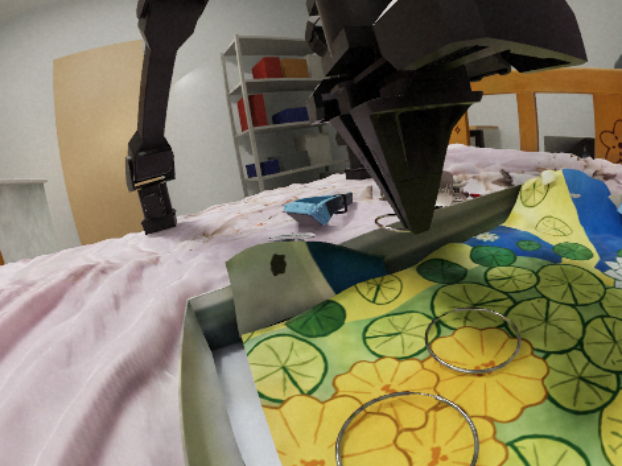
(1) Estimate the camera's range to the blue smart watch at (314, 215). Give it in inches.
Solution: Close to 13.3 inches.
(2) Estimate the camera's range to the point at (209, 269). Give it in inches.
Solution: Close to 9.8 inches.
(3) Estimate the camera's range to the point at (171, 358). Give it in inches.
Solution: Close to 5.8 inches.
